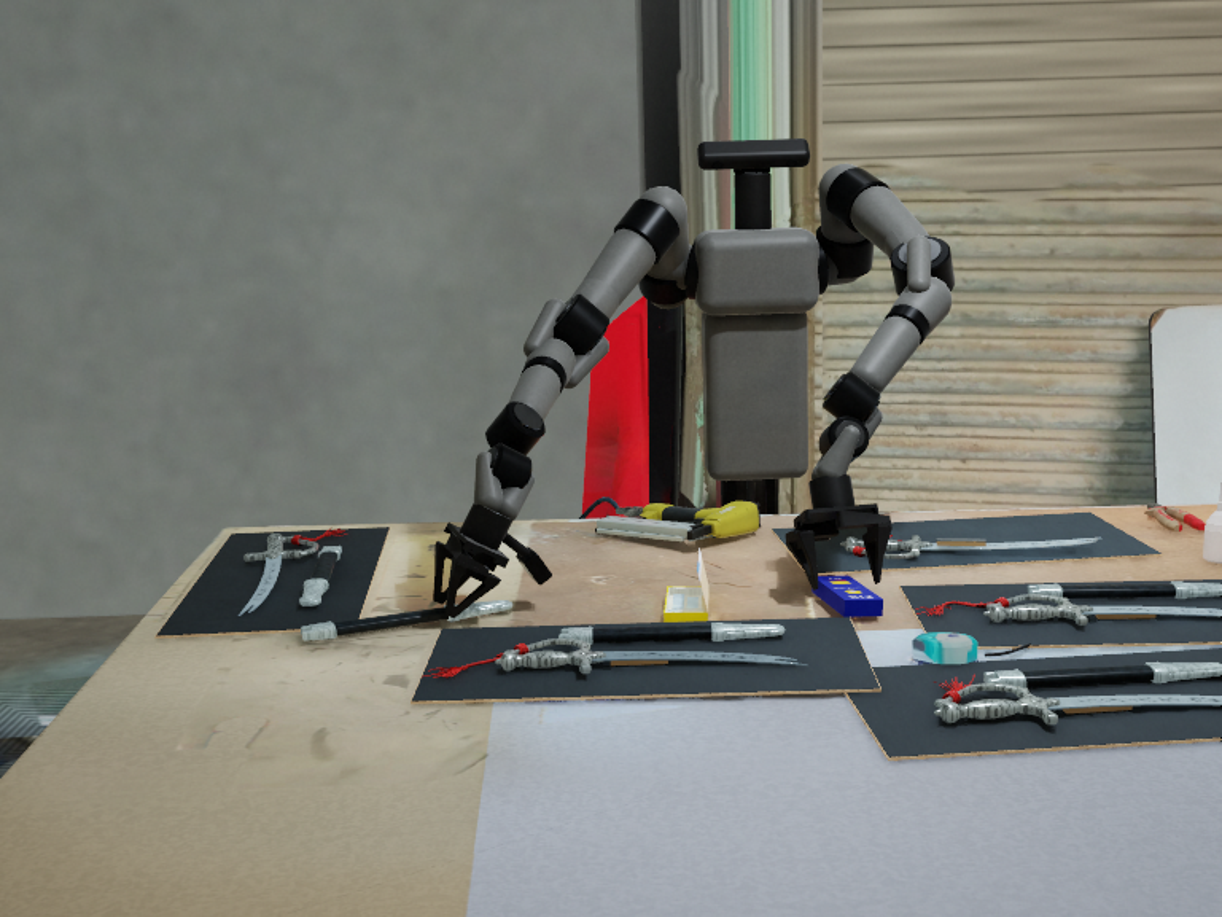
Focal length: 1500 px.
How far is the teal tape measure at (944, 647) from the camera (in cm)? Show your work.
Physical size ≈ 7.4 cm
Edge pixels: (912, 647), (976, 647)
Apparent size = 976 - 912 = 64 px
Distance = focal length × physical size / apparent size = 1500 × 7.4 / 64 = 173.4 cm
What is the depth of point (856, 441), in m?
2.00
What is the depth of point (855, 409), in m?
2.03
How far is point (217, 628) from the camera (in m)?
1.95
